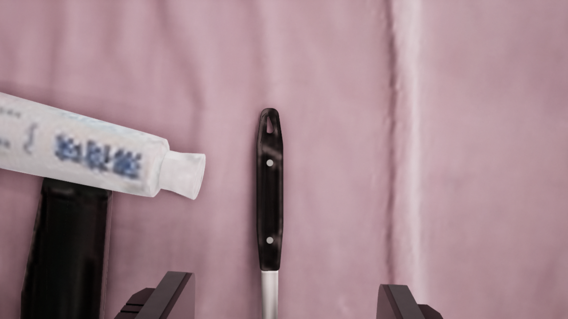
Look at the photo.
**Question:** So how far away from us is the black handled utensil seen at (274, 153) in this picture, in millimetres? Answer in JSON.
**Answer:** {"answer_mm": 333}

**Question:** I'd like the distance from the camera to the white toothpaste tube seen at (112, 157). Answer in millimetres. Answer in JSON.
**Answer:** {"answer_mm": 316}

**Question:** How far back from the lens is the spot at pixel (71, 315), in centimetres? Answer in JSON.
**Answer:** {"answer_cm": 34.6}

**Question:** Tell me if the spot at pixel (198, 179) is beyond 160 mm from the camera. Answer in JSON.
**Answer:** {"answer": true}

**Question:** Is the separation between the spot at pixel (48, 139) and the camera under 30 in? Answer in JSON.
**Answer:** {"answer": true}

